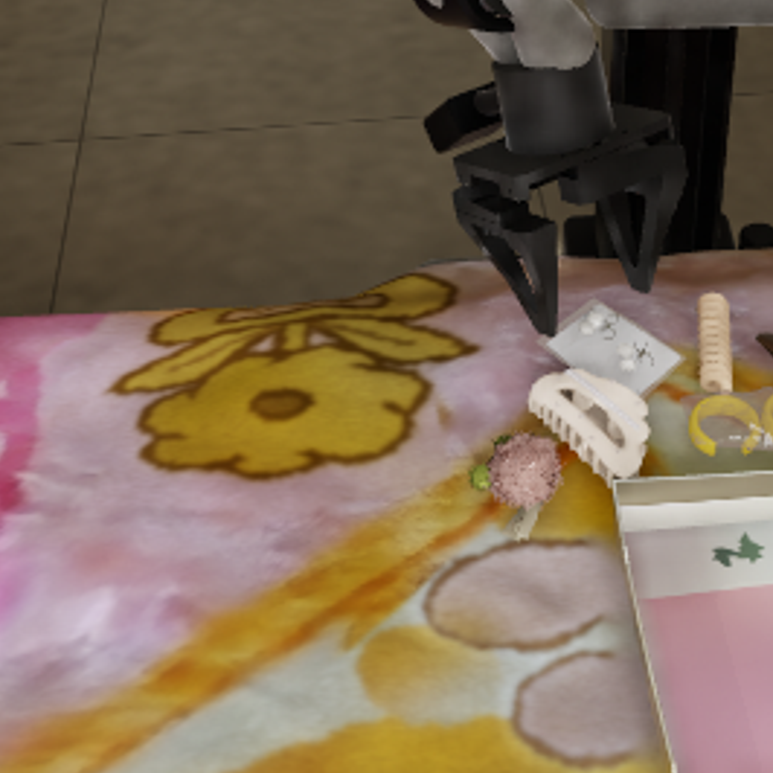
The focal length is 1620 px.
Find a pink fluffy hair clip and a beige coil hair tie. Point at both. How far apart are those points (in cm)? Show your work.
Pink fluffy hair clip: at (527, 483), depth ≈ 80.0 cm
Beige coil hair tie: at (713, 321), depth ≈ 88.4 cm
Difference in the image plane ≈ 12.8 cm
Depth difference = 88.4 - 80.0 = 8.4 cm
Total distance = √(difference in the image plane² + depth difference²) = √(12.8² + 8.4²) = 15.3 cm
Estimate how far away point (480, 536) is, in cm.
80.0
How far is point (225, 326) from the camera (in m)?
0.945
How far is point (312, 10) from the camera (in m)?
2.484
